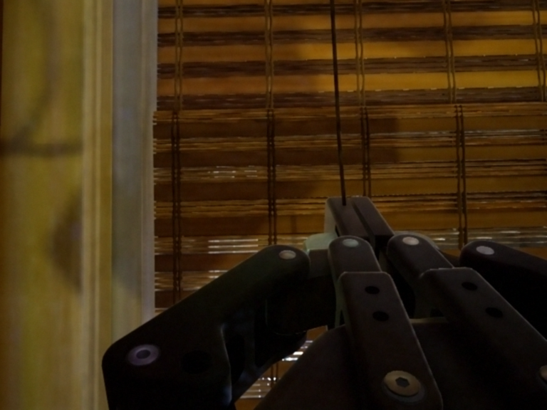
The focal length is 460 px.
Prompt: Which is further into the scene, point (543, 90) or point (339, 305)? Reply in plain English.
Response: Looks like point (543, 90).

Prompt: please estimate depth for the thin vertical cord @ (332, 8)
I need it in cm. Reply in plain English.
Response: About 15.3 cm from the camera.

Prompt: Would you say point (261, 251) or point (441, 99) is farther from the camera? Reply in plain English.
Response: That's point (441, 99).

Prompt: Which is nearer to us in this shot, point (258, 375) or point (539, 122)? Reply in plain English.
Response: Point (258, 375) is nearer the lens.

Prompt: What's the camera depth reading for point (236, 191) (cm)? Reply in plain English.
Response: 24.3 cm.

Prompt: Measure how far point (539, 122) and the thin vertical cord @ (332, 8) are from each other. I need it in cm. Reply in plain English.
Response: Best guess: 15.5 cm.

